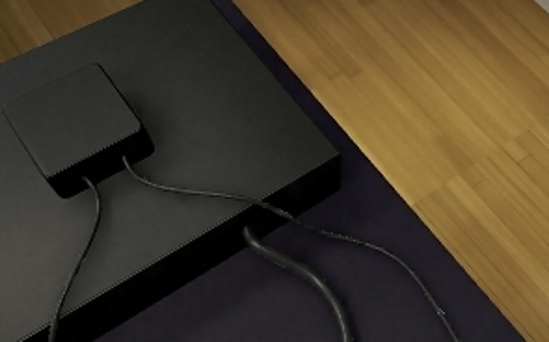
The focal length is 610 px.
What depth does the camera see the point at column 107, row 121 at (inches)? No need to be exact. Answer in JSON. -> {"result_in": 29}
What depth does the camera see the point at column 296, row 149 at (inches)? No need to be exact. Answer in JSON. -> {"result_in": 30}
What depth does the camera see the point at column 529, row 324 at (inches)? No need to be exact. Answer in JSON. -> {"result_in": 59}
What depth does the camera see the point at column 79, row 337 at (inches)? No need to be exact. Answer in JSON. -> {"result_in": 28}
